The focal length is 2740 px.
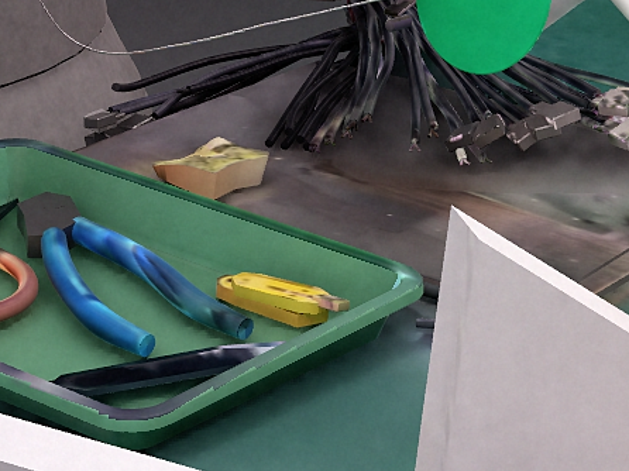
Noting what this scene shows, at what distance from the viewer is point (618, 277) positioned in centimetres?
106.5

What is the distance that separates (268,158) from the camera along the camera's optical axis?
1.178 metres

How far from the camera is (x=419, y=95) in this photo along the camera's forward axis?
1.197 metres

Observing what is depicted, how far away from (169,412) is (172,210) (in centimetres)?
18.8

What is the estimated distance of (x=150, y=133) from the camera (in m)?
1.206

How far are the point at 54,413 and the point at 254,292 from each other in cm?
11.5

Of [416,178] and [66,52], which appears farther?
[66,52]

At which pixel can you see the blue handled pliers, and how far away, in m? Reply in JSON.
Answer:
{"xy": [61, 233], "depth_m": 1.065}

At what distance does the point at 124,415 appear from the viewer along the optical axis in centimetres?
89.9

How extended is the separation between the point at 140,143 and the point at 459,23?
216mm

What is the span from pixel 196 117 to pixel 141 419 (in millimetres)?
347

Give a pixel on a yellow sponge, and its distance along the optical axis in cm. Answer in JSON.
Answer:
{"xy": [213, 169], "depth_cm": 112.2}

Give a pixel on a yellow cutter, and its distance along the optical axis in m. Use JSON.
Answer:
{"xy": [250, 294], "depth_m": 1.022}

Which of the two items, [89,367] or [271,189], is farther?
[271,189]

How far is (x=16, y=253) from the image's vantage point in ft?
3.538

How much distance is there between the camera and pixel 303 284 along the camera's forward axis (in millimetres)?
1024

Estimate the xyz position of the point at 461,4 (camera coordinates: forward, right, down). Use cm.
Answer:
(102.1, 5.5, -8.6)

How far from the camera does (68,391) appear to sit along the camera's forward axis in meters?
0.915

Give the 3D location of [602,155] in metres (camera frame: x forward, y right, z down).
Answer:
(1.191, 0.126, -0.035)

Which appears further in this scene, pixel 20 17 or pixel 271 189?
pixel 20 17
